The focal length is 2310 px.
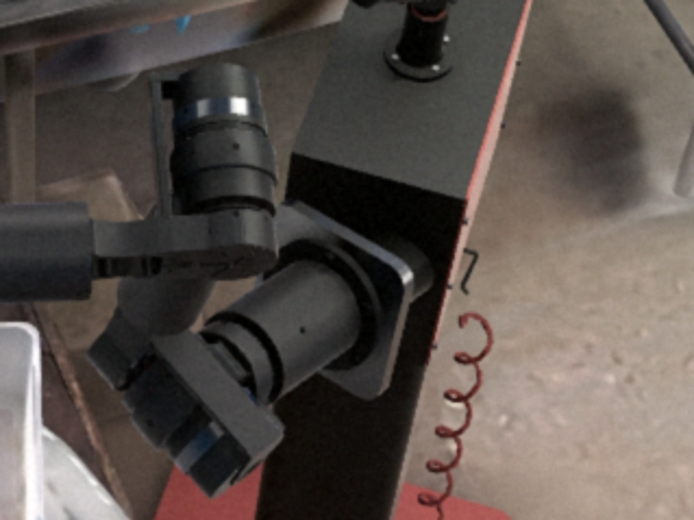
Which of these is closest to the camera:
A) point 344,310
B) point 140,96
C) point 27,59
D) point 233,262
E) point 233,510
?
point 233,262

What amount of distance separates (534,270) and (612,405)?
256mm

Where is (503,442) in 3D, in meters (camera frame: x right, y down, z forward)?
(0.221, 0.258, 3.265)

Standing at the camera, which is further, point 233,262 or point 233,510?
point 233,510

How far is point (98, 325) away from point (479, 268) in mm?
639

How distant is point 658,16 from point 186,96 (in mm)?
1921

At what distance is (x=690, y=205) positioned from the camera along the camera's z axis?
356.7cm

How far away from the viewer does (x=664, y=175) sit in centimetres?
360.0

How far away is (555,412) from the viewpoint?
330.7 centimetres

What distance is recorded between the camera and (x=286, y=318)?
79.38 inches

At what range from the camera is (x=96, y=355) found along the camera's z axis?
1.954 meters

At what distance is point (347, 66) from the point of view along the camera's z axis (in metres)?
2.171

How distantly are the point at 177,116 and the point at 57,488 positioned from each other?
56.4 centimetres

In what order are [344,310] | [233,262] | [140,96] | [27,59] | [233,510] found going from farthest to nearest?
[140,96], [233,510], [27,59], [344,310], [233,262]

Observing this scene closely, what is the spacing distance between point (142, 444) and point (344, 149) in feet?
3.869

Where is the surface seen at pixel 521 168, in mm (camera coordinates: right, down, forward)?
(268, -141, 3581)

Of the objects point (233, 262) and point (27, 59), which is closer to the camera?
point (233, 262)

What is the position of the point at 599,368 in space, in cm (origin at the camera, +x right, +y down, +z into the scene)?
(36.5, 15.8, 336.2)

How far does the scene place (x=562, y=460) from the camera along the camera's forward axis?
3.258 m

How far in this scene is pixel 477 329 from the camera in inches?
133.14

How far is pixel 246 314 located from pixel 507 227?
154.0cm

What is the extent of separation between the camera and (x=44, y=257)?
5.258 ft

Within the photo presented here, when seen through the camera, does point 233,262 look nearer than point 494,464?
Yes
